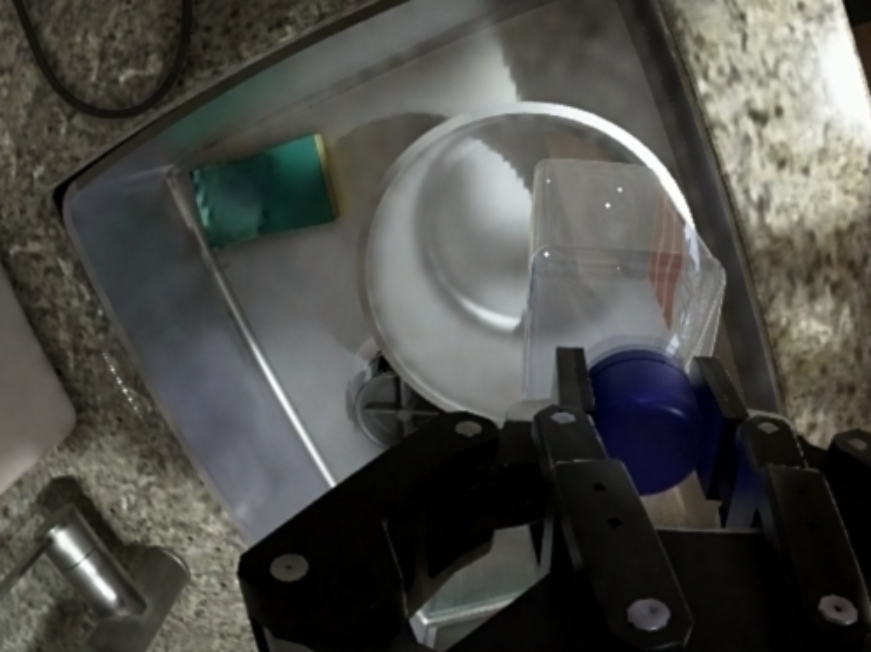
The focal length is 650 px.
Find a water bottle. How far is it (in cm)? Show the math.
Location: (613, 231)
Edge pixels: (528, 278), (723, 289)
Span in the image = √((723 − 528)² + (289 − 278)²) = 195 px
Physical span ≈ 5.7 cm
Distance = focal length × physical span ÷ span in the image = 650 × 5.7 ÷ 195 = 19.0 cm
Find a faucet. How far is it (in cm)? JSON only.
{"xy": [142, 612], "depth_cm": 36.2}
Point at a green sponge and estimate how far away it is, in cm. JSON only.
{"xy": [275, 203], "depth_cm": 46.0}
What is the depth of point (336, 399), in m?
0.54
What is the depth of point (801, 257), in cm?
33.3
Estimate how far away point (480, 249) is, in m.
0.49
